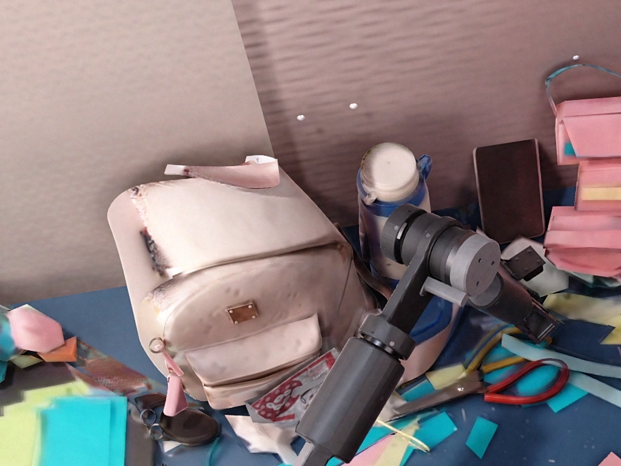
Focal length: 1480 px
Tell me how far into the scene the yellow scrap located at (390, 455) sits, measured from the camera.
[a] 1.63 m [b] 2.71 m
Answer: a
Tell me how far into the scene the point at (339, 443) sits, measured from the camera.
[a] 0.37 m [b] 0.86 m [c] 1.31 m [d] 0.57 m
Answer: c
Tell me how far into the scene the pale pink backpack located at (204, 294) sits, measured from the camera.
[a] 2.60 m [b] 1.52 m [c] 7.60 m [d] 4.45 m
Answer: b
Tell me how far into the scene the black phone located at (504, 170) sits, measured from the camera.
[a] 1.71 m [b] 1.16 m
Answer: a
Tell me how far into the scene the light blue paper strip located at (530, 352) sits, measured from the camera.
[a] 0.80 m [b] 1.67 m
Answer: b
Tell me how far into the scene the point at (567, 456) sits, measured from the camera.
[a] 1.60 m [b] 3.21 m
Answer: a
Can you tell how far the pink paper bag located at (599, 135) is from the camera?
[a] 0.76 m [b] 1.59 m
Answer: b
